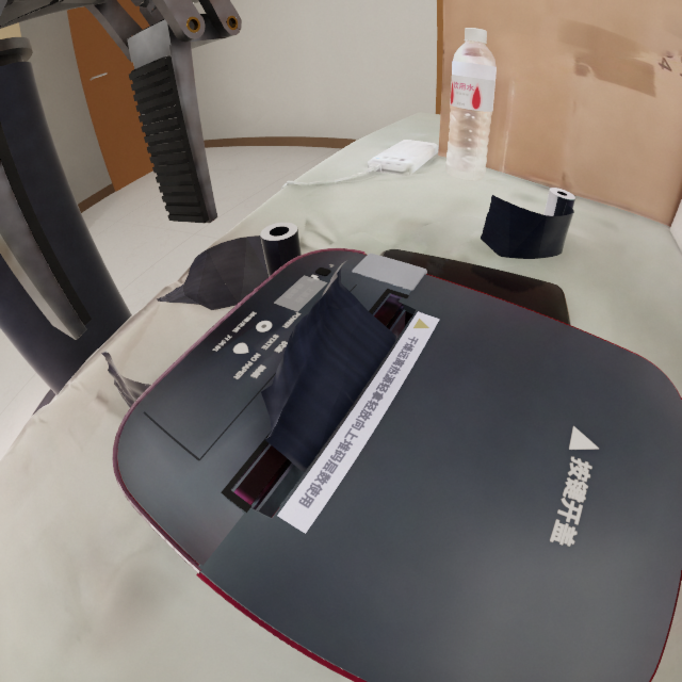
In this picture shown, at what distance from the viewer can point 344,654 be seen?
0.152 ft

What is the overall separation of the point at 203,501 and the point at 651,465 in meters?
0.12

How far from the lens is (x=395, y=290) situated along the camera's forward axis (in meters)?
0.12

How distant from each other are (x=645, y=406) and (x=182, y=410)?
0.455 ft

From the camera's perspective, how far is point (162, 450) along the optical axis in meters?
0.08

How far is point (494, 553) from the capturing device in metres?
0.06

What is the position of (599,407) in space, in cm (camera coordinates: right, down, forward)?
(7.4, 1.9, 7.9)

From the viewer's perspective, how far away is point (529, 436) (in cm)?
7.6

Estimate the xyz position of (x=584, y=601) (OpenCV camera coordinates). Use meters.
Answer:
(0.052, 0.056, 0.046)

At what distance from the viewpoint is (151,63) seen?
0.237 feet

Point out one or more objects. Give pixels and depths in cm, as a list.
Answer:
- dark paper strip (328, 361): 8.9 cm
- clear plastic water bottle (474, 136): 39.2 cm
- white rectangular slab (413, 151): 49.6 cm

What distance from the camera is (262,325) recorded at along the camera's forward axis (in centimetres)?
10.9

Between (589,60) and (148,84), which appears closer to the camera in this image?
(148,84)

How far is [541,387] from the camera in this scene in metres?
0.09

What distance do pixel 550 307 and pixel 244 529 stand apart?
26.0cm

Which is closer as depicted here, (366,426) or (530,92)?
(366,426)

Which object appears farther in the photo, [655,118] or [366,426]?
[655,118]
